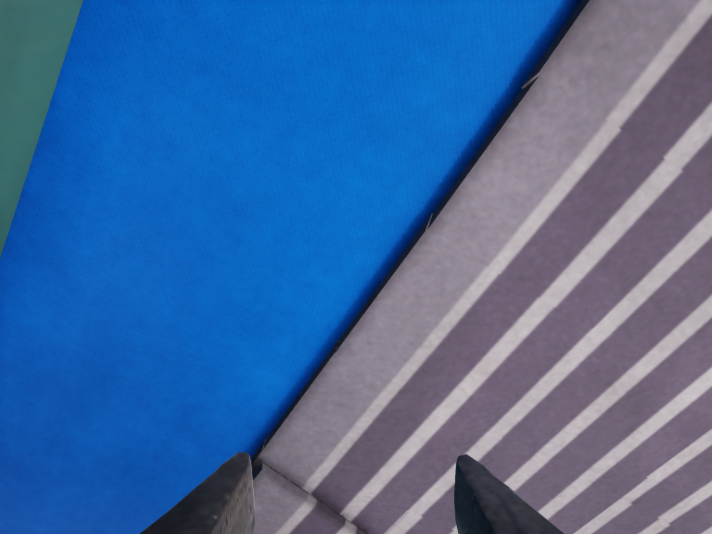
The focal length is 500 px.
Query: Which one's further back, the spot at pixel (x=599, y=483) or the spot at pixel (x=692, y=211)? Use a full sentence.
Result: Between the spot at pixel (x=692, y=211) and the spot at pixel (x=599, y=483), the one that lies farther from the camera is the spot at pixel (x=599, y=483).
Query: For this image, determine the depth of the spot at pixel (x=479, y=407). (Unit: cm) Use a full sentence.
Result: The estimated depth of the spot at pixel (x=479, y=407) from the camera is 20.8 cm.
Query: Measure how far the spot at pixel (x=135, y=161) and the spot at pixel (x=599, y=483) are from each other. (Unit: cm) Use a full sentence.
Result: A straight line from the spot at pixel (x=135, y=161) to the spot at pixel (x=599, y=483) would be 23.5 cm long.
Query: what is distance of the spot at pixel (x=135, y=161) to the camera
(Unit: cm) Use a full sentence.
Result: The spot at pixel (x=135, y=161) is at a depth of 16.7 cm.
